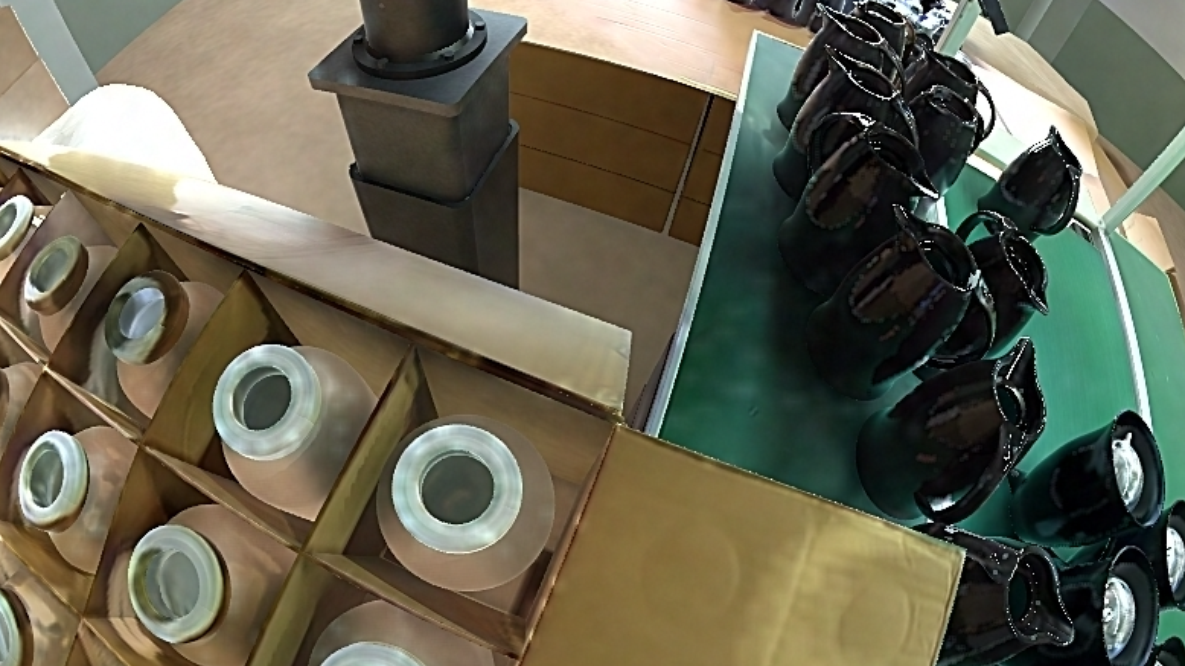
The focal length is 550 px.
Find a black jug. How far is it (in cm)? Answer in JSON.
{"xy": [977, 430], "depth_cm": 34.5}
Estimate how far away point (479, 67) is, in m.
0.45
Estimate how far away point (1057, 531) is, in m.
0.38
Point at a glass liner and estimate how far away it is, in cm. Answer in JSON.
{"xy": [480, 470], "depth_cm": 36.7}
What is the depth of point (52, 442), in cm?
21.5
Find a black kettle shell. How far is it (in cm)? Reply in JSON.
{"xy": [853, 331], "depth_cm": 47.4}
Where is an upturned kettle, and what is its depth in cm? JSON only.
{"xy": [1095, 468], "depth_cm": 33.7}
